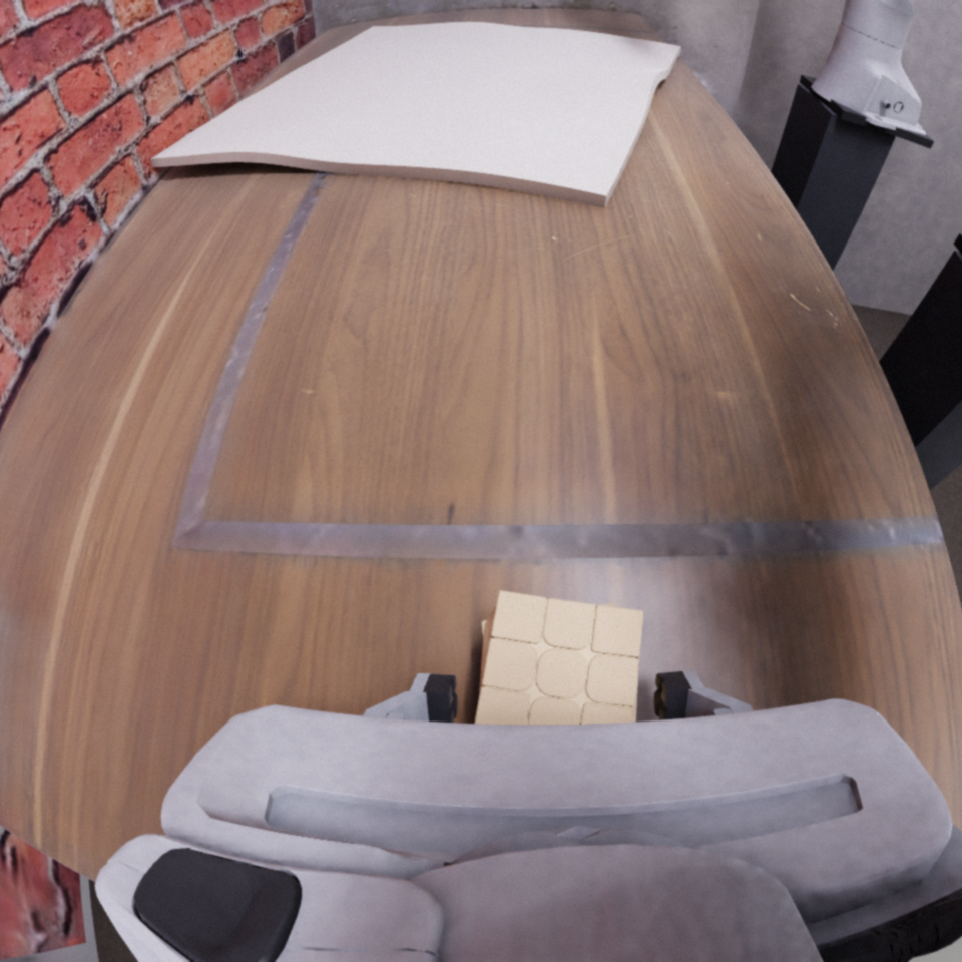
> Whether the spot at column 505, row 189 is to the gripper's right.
no
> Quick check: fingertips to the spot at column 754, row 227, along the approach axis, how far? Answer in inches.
9.4 in in the pointing direction.
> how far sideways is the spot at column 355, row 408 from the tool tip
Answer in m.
0.115 m left.
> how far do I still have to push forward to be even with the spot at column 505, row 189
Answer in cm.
25.7 cm from the fingertips.
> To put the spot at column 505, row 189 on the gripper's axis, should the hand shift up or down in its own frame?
It's up.
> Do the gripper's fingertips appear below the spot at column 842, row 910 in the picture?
No.
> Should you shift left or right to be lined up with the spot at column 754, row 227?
Right, as far as I can tell.
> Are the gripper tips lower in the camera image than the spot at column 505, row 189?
Yes.
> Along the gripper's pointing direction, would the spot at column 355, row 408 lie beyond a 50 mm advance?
yes
